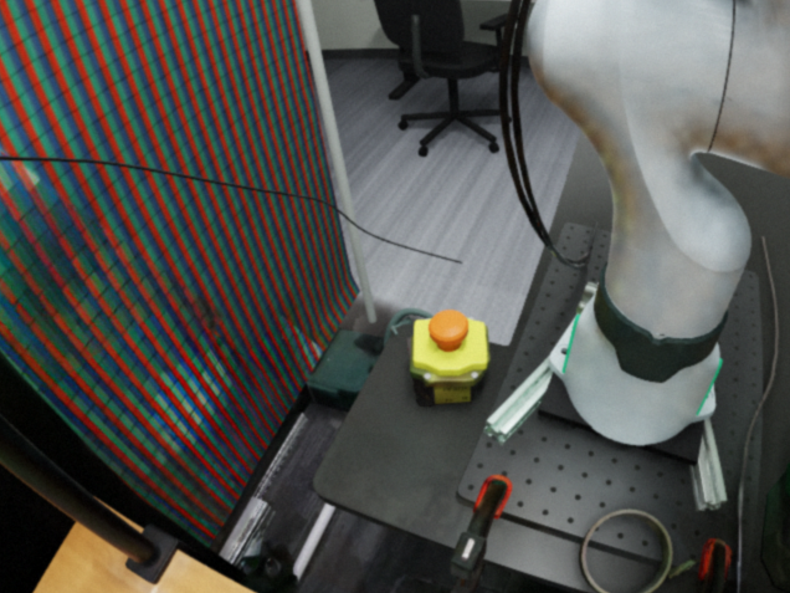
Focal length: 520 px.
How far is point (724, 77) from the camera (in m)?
0.207
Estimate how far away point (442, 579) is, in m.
1.233
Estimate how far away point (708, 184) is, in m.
0.306
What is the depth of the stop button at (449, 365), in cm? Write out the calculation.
True size ≈ 10.3 cm
Opposite edges: (445, 310), (453, 403)
Apparent size = √((453 - 445)² + (403 - 310)²) = 93 px
Distance from the camera = focal length × true size / apparent size = 520 × 10.3 / 93 = 57.6 cm
